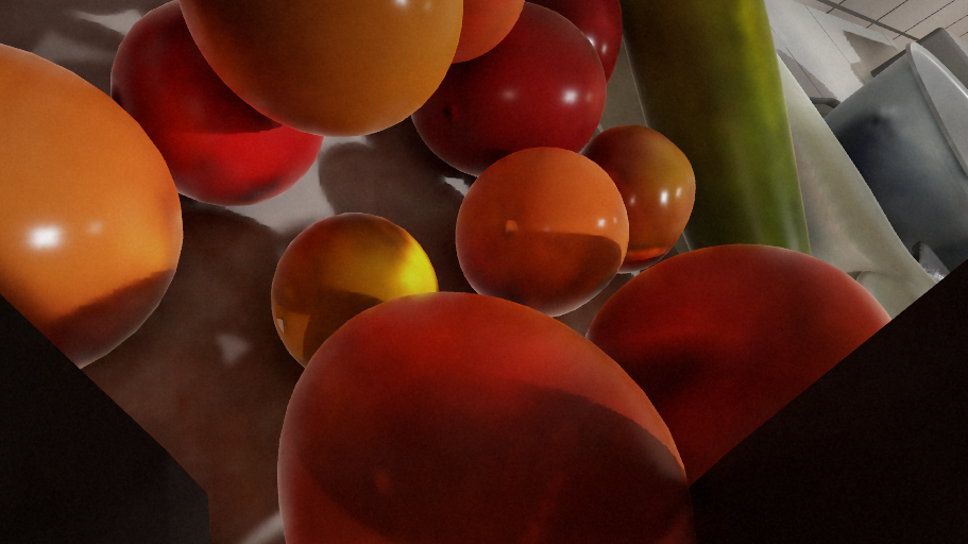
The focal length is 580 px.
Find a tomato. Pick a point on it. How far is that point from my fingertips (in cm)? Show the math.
Where the fingertips would meet: pixel (443, 525), depth ~ 9.1 cm
Tomato: pixel (523, 216), depth ~ 18.5 cm
Ahead = object depth - fingertip depth = 18.5 - 9.1 = 9.4 cm
Right of the fingertips ~ 2.9 cm
Down from the fingertips ~ -5.8 cm
Distance = sqrt(ahead**2 + right**2 + down**2) = sqrt(9.4**2 + 2.9**2 + (-5.8)**2) = 11.4 cm
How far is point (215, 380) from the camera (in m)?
0.159
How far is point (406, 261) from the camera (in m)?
0.150
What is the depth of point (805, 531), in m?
0.062
